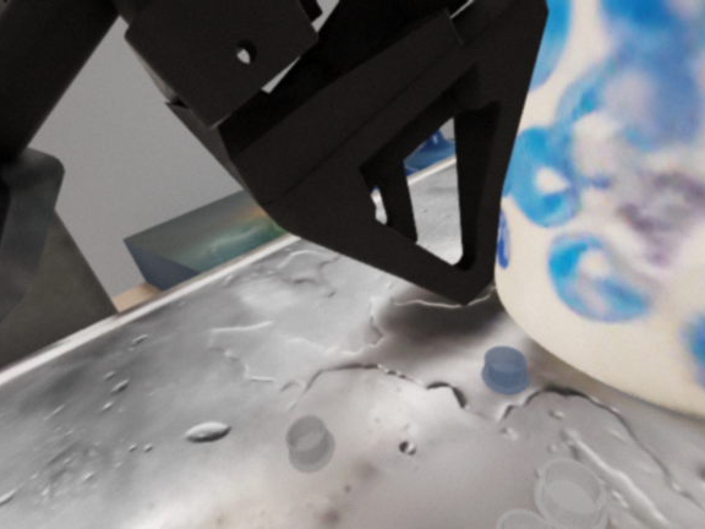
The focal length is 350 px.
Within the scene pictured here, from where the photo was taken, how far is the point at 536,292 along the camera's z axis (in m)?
0.180

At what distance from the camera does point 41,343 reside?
34.6 cm

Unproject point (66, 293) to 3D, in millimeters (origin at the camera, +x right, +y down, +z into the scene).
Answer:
(-290, 29, 354)

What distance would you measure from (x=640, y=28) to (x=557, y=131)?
3.8 cm

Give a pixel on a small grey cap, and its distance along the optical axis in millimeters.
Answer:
(302, 453), 156 millimeters

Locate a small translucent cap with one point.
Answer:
(572,505)

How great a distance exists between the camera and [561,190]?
0.144 metres

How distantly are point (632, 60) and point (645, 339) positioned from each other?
4.04 inches

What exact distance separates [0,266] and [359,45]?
3.77 inches

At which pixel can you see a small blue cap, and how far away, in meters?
(513, 366), 0.188 meters

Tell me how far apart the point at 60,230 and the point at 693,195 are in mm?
461

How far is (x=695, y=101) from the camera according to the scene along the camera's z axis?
10.1cm

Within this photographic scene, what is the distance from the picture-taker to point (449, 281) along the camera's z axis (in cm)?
10.4

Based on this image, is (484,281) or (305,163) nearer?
(305,163)

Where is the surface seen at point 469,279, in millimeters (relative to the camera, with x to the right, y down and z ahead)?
(36, 5, 109)

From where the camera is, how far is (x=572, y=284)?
15.7 centimetres

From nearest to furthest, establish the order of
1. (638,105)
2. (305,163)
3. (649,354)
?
(305,163)
(638,105)
(649,354)

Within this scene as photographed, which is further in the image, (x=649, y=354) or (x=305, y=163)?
(x=649, y=354)

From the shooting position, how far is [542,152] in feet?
0.480

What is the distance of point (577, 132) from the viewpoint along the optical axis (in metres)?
0.130
